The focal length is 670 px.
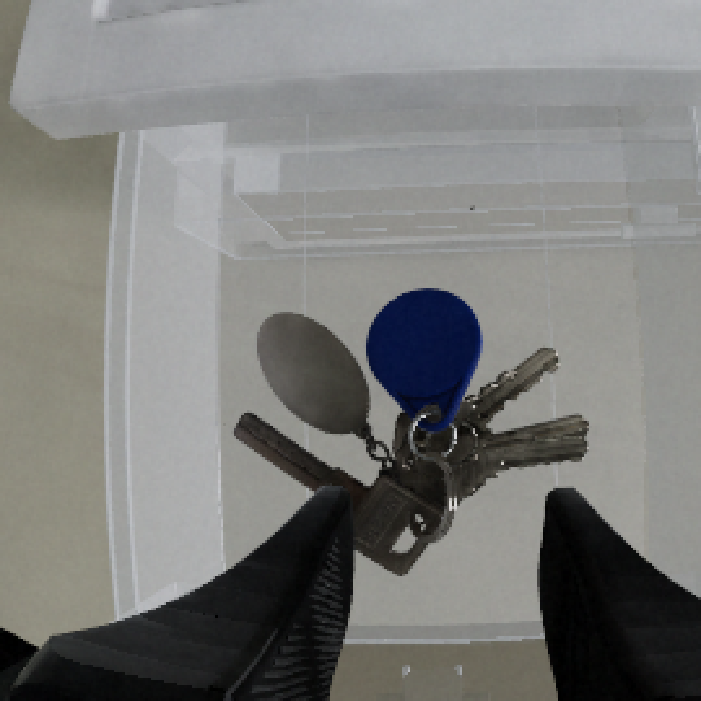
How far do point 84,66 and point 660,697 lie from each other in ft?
0.468

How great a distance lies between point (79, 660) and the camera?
0.056 m

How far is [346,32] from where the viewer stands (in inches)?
4.55

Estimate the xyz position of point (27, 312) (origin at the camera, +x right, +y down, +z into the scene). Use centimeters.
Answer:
(-20.1, -1.8, 38.3)

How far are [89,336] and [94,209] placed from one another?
0.076m

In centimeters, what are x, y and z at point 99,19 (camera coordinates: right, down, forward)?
(-5.6, -6.9, 12.5)

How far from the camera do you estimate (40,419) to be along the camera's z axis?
0.377 m

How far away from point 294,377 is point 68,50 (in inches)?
4.14

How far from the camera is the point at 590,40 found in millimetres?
109

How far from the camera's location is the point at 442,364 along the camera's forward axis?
17.3 centimetres

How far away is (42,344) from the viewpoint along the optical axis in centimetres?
38.0

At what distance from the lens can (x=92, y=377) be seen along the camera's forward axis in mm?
373

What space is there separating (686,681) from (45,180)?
426 mm

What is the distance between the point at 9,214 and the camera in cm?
39.0
